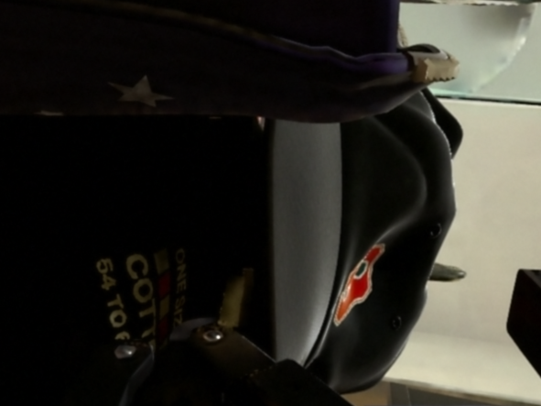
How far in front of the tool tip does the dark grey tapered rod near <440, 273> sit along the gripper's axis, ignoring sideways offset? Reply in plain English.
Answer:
The dark grey tapered rod near <440, 273>: 318 millimeters.
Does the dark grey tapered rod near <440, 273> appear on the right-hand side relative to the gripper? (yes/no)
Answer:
Yes.
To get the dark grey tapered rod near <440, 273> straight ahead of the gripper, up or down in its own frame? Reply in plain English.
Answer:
Move down.
